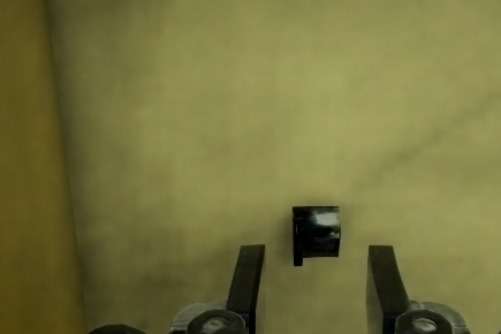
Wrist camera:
[request] For pixel (x=5, y=61), give the up-or-down offset from the gripper's boresight in the wrist image.
[reply] 5.9 cm up
[request] How far must the end effector travel sideways and vertically to aim directly at pixel (x=161, y=211)?
[reply] 5.5 cm left and 0.2 cm up
[request] Is pixel (x=54, y=200) to the gripper's left or to its right?
[reply] Left
